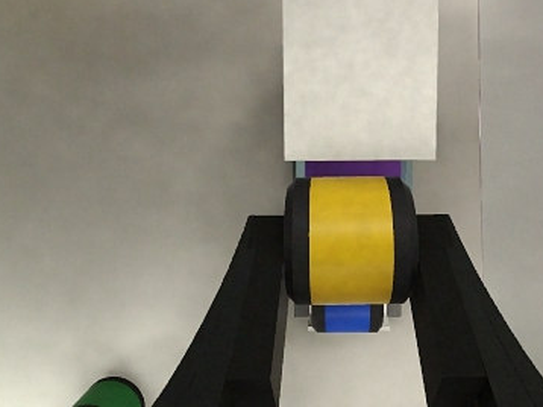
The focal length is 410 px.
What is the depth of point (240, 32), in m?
0.243
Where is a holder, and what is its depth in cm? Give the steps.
Pixel: (332, 35)
Opposite edges: (283, 69), (436, 69)
Span in pixels = 436 − 283 = 153 px
True span ≈ 4.4 cm
Distance from the camera = focal length × true span ÷ span in pixels = 410 × 4.4 ÷ 153 = 11.8 cm
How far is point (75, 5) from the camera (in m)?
0.242
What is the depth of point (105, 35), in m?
0.243
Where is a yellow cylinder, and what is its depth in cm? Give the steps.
Pixel: (325, 230)
Opposite edges: (283, 240), (418, 240)
Span in pixels = 418 − 283 = 135 px
True span ≈ 3.6 cm
Distance from the camera = focal length × true span ÷ span in pixels = 410 × 3.6 ÷ 135 = 10.9 cm
